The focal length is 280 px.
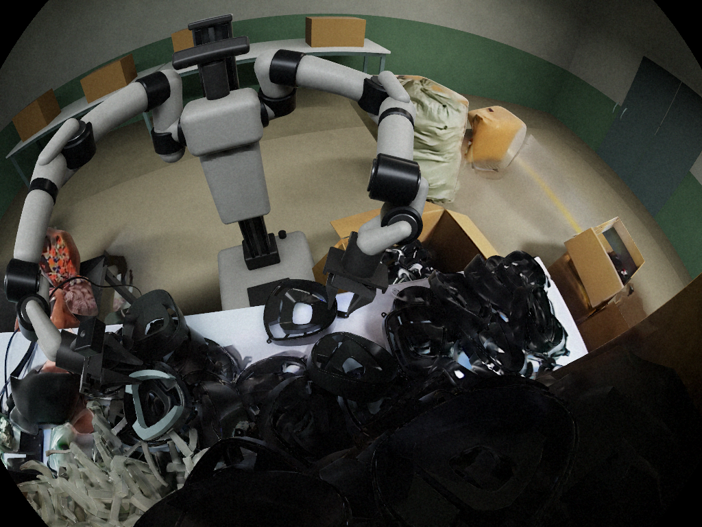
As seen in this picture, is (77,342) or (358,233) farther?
(358,233)

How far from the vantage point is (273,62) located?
1.529 ft

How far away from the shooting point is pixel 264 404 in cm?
32.2

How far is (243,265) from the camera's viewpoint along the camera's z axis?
1.243 m

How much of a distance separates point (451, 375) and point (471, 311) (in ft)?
0.528

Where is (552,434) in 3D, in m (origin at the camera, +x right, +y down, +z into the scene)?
(0.140, 0.118, 0.130)

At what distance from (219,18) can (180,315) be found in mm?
665

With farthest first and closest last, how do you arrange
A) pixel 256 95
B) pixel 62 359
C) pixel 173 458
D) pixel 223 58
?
1. pixel 256 95
2. pixel 223 58
3. pixel 173 458
4. pixel 62 359

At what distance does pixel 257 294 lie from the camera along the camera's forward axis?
1154mm

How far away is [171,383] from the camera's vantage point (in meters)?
0.345

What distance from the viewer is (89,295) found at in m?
0.741

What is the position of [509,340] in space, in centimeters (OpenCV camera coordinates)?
(32.6, 15.9, 49.1)

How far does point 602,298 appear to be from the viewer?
1.018 meters

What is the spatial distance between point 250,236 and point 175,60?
0.757 metres

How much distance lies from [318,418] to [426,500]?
11.72 inches

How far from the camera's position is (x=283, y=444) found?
0.289m

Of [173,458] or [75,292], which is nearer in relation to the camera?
[173,458]

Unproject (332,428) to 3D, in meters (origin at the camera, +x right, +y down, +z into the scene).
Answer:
(-0.030, 0.260, 0.383)

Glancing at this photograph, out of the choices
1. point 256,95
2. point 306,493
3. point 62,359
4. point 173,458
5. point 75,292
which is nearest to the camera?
point 306,493

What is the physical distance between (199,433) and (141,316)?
0.244 meters

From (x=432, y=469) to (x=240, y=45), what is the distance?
731 millimetres

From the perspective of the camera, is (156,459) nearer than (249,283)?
Yes

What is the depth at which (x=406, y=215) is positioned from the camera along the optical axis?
0.353 meters
